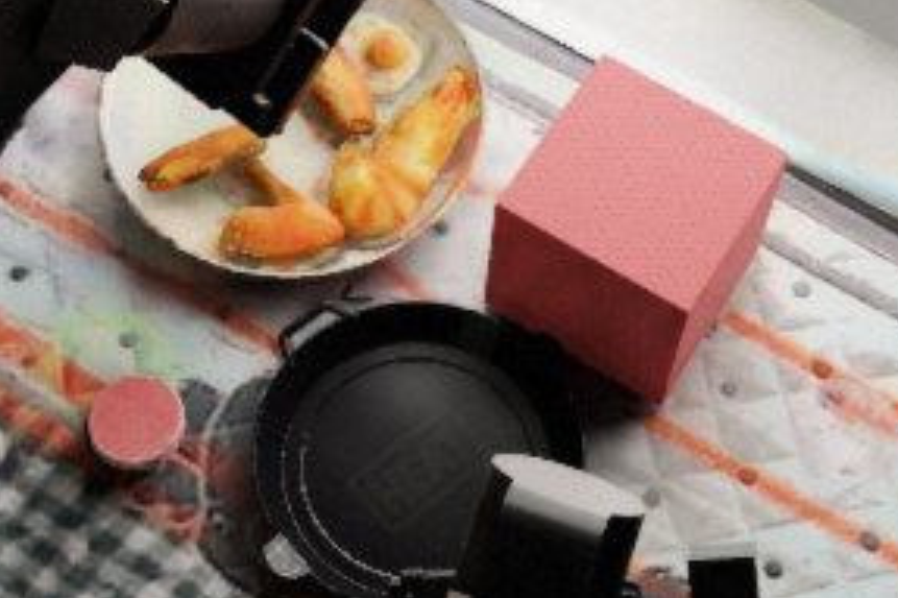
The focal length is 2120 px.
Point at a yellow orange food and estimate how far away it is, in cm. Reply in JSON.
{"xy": [370, 214], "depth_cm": 102.9}
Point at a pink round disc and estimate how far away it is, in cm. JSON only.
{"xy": [136, 414], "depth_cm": 96.8}
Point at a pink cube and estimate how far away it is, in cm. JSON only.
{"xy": [646, 201], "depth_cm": 95.5}
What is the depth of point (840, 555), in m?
0.97
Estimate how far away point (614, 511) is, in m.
0.73
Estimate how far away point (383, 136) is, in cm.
106.2
